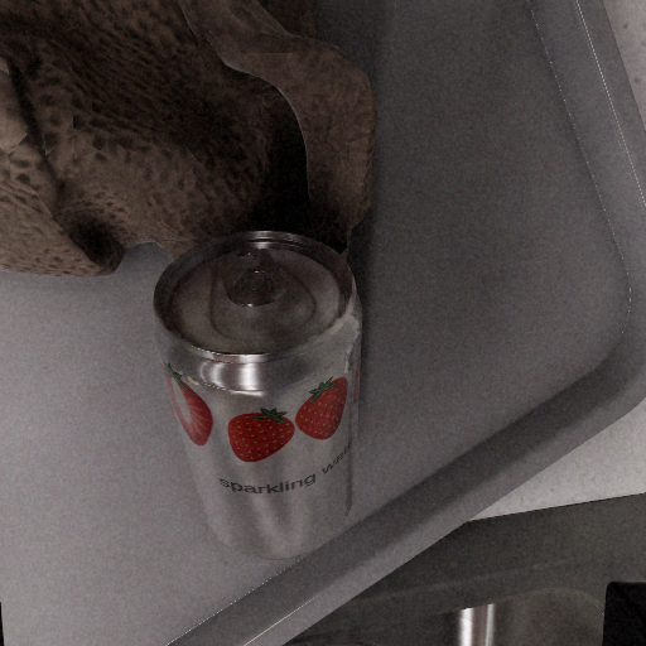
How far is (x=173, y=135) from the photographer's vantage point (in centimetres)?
16.1

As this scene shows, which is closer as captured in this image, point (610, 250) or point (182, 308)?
point (182, 308)

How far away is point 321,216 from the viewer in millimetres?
197

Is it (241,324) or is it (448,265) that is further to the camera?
(448,265)

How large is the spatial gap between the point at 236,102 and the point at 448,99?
0.314ft

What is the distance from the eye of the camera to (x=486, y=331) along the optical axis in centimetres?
25.4

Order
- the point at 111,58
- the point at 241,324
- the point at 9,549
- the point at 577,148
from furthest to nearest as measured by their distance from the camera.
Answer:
the point at 577,148
the point at 9,549
the point at 111,58
the point at 241,324

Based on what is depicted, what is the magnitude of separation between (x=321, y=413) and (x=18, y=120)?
106 millimetres

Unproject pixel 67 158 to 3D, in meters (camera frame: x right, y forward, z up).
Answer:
(-0.067, 0.149, 0.043)

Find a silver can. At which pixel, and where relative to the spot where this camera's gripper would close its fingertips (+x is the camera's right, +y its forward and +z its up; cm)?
(284, 488), offset (-0.9, 8.1, -0.7)

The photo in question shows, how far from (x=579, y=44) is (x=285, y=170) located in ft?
0.427

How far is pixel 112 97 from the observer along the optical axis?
162mm

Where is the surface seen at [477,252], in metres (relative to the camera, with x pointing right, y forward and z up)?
(0.066, 0.246, 0.030)

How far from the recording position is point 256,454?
155 mm

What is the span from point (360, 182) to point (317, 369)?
0.061 m

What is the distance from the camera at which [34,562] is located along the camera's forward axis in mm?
225

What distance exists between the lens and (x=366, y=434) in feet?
0.817

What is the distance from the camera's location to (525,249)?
0.252 metres
